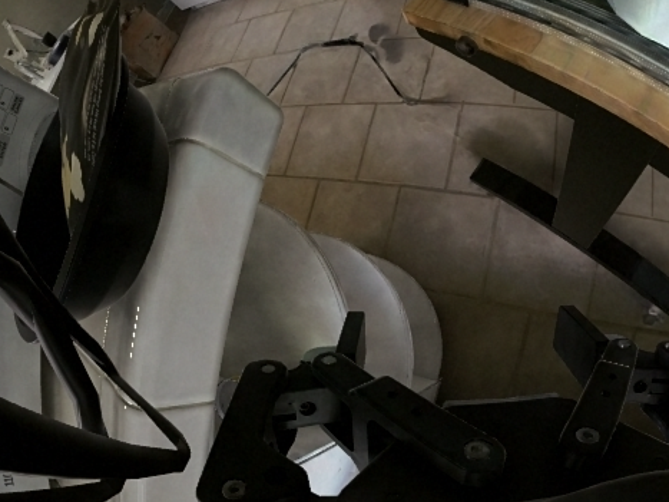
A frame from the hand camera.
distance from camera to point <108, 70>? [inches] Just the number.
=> 5.1
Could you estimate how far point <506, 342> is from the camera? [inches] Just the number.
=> 35.9
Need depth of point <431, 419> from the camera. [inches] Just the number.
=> 3.0
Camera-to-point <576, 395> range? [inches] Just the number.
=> 31.1
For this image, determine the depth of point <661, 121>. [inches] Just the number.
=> 9.5
